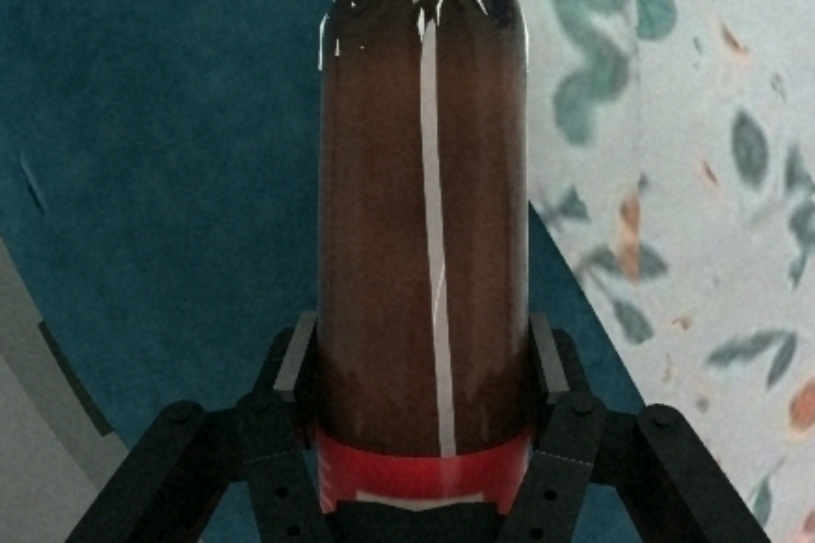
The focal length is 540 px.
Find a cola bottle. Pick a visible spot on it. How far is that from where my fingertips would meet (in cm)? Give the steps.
Where the fingertips would meet: at (423, 342), depth ≈ 15.6 cm
Cola bottle: at (436, 173), depth ≈ 11.9 cm
Forward = object depth - fingertip depth = 11.9 - 15.6 = -3.7 cm
Right of the fingertips ≈ 0.4 cm
Down from the fingertips ≈ -4.8 cm
Total distance = sqrt(forward^2 + right^2 + down^2) = sqrt((-3.7)^2 + 0.4^2 + (-4.8)^2) = 6.1 cm
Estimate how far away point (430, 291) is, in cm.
11.8
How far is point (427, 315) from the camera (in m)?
0.117
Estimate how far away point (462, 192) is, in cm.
12.0
